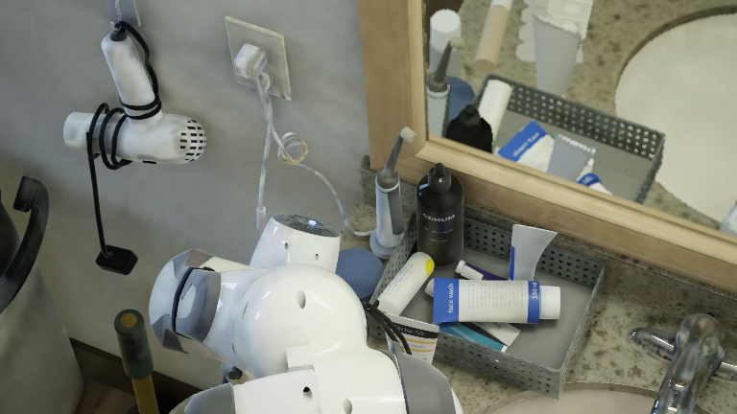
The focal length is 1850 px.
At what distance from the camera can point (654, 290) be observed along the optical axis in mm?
2062

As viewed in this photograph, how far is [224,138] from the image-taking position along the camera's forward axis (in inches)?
88.52

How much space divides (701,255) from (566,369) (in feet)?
0.636

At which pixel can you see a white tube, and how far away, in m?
(478,300), 2.064 m

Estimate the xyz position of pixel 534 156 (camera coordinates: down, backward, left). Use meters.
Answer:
(-0.054, -1.994, -0.178)

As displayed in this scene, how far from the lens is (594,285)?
2.106 m

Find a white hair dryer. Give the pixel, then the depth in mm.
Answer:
(99, 133), 2241 mm

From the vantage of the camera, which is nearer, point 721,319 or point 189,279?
point 189,279

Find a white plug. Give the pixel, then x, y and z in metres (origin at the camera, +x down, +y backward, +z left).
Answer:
(251, 56), at (-0.166, -2.029, 0.128)

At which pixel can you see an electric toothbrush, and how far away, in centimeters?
(394, 227), 209.1 centimeters

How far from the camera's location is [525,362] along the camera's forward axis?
200.1cm

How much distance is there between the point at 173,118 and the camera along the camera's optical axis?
2.219 metres

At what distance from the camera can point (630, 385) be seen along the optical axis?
204.4 cm

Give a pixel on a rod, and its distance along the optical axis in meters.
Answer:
(131, 319), 2.636 meters

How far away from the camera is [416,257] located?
6.916 ft

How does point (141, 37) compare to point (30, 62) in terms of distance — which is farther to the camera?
point (30, 62)

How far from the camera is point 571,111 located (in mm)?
1901

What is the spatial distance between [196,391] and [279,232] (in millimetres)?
1137

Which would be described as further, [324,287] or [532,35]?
[532,35]

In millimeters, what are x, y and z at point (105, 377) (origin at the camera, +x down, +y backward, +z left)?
(277, -3012, 428)

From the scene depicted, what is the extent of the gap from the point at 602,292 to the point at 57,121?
759 millimetres

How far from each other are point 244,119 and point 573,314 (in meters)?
0.452
